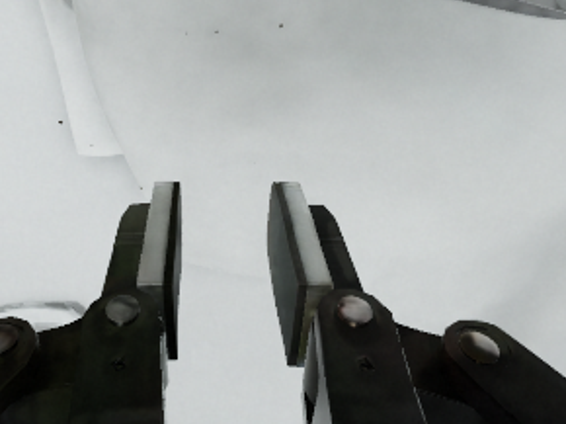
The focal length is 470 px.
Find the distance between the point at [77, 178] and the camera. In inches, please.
7.5in, roughly.
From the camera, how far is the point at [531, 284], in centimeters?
Depth: 20.9cm.
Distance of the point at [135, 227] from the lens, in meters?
I'd estimate 0.100m.
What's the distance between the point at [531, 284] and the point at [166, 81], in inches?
Somewhere around 6.3in.
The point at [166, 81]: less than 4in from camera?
No.
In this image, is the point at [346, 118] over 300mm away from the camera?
No.
